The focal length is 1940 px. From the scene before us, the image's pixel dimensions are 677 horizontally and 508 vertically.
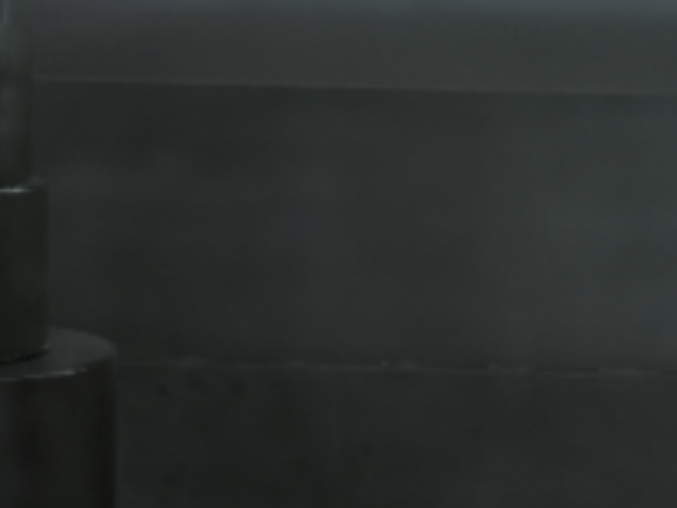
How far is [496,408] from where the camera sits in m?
0.321

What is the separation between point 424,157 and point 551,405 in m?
0.046

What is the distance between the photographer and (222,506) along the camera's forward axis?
0.330m

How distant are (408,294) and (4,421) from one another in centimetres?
9.6

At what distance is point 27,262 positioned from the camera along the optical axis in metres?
0.254

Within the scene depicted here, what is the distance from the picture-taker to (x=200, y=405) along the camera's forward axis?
32.9 centimetres

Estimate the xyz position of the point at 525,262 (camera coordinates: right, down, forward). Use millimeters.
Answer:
(31, 1, 319)

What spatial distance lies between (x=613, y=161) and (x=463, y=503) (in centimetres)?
6.2

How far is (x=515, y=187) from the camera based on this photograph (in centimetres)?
31.8

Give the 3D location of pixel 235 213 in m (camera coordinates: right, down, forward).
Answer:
(-0.017, -0.007, 0.326)

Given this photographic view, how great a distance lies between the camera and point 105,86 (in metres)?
0.327

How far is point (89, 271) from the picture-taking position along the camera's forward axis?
33.1 cm

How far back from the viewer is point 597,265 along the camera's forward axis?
0.317 meters

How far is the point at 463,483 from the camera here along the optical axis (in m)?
0.323

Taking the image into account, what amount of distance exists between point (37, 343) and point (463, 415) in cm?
8.8

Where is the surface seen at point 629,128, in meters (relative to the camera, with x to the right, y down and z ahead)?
(0.047, -0.020, 0.314)

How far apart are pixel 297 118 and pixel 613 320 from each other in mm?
62
